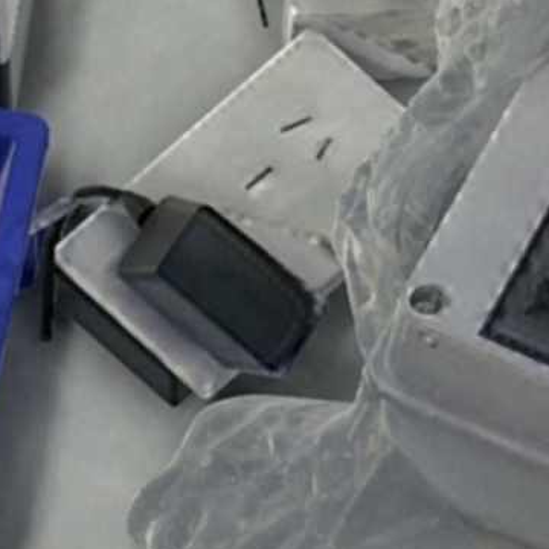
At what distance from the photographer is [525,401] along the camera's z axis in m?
1.198

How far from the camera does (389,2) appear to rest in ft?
4.339

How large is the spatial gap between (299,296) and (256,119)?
9.0cm

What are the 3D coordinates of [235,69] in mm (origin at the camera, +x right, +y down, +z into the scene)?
(-12, -61, 1353)

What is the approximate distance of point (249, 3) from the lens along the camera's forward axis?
53.78 inches

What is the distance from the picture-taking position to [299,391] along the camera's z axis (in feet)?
4.249

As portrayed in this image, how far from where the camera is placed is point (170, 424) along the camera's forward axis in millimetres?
1288

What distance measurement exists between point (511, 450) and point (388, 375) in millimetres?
39

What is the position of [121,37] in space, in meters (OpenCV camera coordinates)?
(-0.046, -0.071, 1.358)

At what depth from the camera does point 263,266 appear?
1.236 metres

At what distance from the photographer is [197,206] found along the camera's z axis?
1.245 metres

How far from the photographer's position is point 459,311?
3.922ft

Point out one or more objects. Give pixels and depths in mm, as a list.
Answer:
- clear plastic bag (343, 520): 1244 mm
- black power adapter (231, 282): 1237 mm
